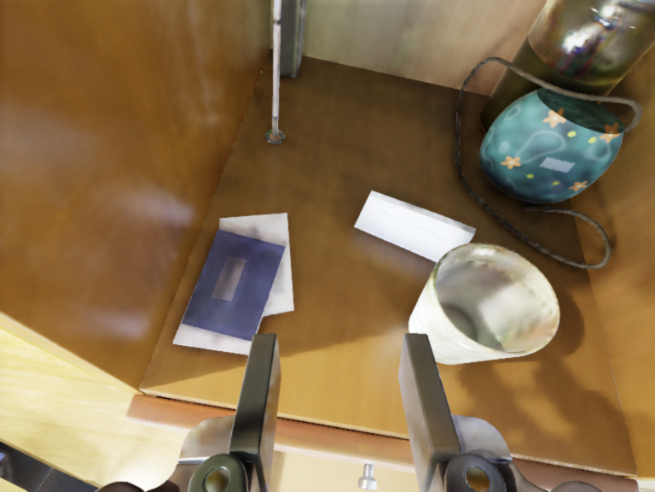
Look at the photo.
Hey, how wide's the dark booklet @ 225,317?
7 cm
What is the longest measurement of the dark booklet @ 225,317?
12 cm
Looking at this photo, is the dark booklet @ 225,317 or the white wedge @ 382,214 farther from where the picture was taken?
The white wedge
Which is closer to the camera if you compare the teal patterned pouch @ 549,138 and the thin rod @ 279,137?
The teal patterned pouch
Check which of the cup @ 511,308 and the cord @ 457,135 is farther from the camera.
The cord
